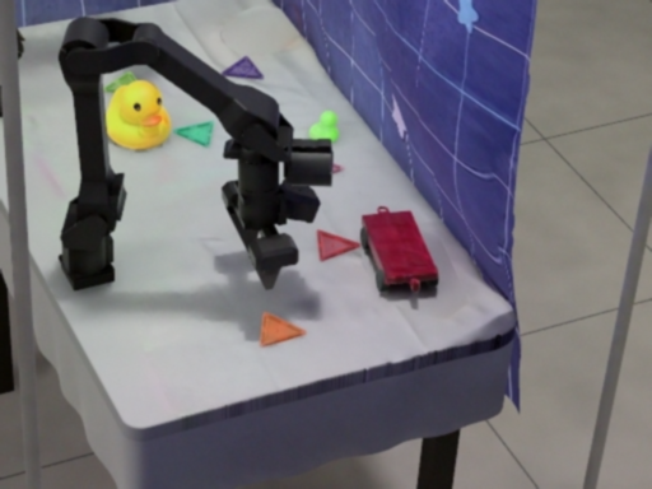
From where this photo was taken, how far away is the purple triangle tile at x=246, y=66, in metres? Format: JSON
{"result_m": 3.10}
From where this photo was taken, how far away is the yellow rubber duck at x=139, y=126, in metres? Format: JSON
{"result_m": 2.88}
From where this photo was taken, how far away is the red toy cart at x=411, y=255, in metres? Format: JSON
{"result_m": 2.66}
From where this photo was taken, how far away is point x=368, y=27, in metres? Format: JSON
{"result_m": 2.84}
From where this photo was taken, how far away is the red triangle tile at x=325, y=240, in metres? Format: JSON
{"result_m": 2.73}
